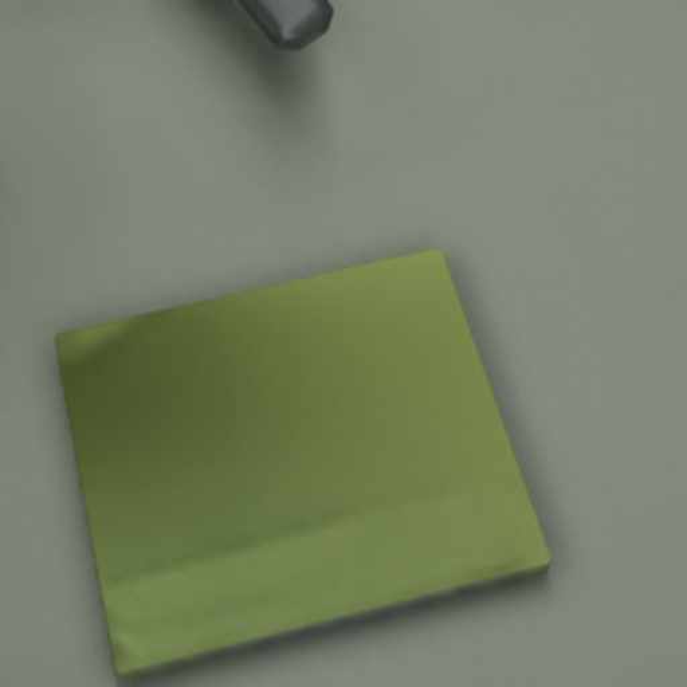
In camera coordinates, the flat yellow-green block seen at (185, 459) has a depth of 46 cm.
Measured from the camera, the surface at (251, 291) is 48 cm away.
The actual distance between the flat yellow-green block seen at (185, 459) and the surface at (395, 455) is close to 6 cm.
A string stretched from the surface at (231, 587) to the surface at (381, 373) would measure 7 cm.
